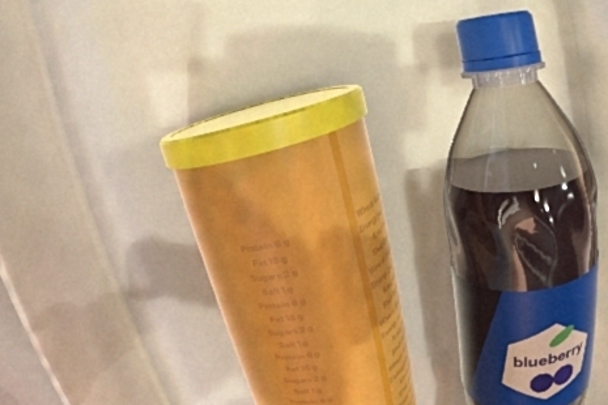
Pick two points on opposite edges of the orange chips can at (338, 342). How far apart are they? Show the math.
Actual size ≈ 6.2 cm
Edge pixels: (242, 368), (405, 324)
Apparent size = sqrt((405 - 242)^2 + (368 - 324)^2) = 169 px
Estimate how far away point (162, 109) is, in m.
0.196
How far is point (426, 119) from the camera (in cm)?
19.9
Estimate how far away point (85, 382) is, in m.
0.168
